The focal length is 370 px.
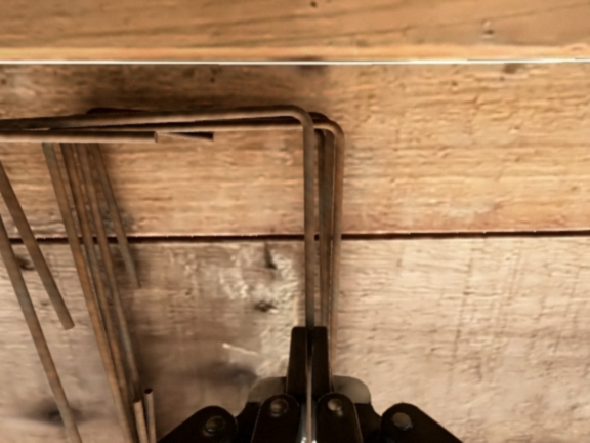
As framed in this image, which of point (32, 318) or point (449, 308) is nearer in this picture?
point (32, 318)

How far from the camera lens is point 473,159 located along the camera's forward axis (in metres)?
0.153

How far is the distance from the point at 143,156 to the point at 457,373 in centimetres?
18.7

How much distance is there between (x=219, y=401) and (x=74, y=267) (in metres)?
0.101

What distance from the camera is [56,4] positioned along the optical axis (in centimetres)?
11.8

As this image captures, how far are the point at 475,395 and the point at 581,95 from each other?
0.511 ft

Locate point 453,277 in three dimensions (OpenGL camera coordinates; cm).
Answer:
(7.5, -2.7, -17.3)

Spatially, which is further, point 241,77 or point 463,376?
point 463,376

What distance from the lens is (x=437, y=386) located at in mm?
196

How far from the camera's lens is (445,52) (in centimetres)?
11.7

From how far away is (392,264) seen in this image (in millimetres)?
171

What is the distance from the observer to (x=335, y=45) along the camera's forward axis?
11.8 centimetres

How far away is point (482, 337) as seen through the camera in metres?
0.184

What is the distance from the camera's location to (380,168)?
0.511 feet

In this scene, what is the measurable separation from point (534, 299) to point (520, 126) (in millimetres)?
86

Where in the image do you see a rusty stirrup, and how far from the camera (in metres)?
(6, 132), 0.125 metres

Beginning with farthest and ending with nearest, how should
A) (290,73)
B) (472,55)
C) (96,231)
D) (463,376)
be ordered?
1. (463,376)
2. (96,231)
3. (290,73)
4. (472,55)

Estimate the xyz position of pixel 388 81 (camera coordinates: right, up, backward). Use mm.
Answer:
(37, 54, -143)
